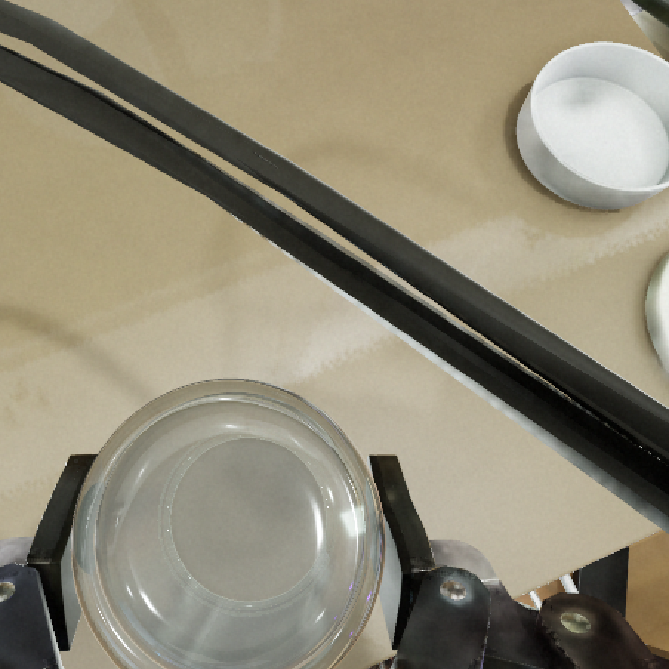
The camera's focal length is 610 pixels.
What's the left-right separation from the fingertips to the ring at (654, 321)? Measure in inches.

right: 6.9 in

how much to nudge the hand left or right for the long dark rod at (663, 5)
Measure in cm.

right: 26.4 cm

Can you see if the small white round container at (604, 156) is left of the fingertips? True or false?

false

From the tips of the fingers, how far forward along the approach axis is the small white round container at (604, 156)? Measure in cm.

15.8 cm

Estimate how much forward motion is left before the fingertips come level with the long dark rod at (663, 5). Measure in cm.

29.6 cm

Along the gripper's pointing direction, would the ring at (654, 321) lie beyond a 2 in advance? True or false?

true

